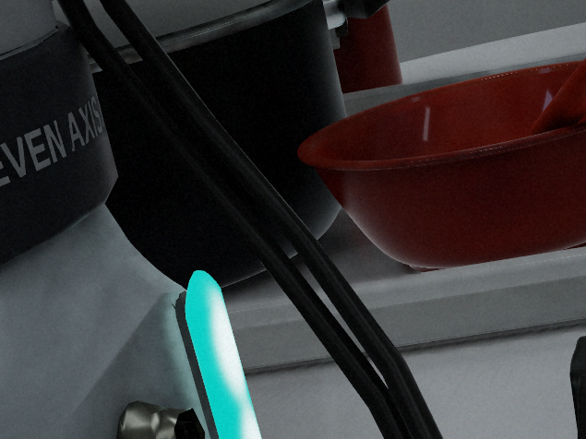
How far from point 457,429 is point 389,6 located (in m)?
1.010

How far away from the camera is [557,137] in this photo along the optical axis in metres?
0.969

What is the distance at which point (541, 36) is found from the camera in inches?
63.76

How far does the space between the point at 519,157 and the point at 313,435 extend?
0.166m

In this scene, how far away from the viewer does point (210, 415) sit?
54.0 centimetres

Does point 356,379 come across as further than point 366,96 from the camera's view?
No

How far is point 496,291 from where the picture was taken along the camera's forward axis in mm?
925

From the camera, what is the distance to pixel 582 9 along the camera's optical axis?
1.847 m

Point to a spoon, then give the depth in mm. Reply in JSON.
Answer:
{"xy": [584, 84], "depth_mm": 939}

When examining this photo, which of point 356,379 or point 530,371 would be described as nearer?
point 356,379

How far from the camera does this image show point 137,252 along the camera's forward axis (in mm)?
523

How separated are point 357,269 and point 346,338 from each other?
60.8cm

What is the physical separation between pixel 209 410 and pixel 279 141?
546 millimetres

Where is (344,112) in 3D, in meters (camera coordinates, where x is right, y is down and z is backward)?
(0.023, -0.048, -1.146)

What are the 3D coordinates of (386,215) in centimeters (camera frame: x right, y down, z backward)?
(3.7, -0.2, -100.9)

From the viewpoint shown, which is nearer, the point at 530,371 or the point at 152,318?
the point at 152,318

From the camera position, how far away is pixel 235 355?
1.712 ft

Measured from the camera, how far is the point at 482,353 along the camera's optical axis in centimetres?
91.8
